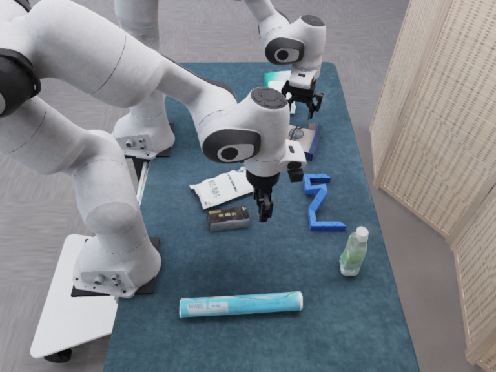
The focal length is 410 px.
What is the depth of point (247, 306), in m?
0.97
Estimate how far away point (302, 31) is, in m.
1.12
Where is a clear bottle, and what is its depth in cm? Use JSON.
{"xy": [356, 257], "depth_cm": 100.6}
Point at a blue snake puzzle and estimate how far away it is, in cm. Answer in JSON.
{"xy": [317, 203], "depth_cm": 118.5}
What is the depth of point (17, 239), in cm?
201.3
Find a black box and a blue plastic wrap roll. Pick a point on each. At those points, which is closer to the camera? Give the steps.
Black box: pixel (238, 216), depth ≈ 115.3 cm
Blue plastic wrap roll: pixel (259, 301), depth ≈ 97.5 cm
Comparison: 97.5 < 115.3
Answer: blue plastic wrap roll
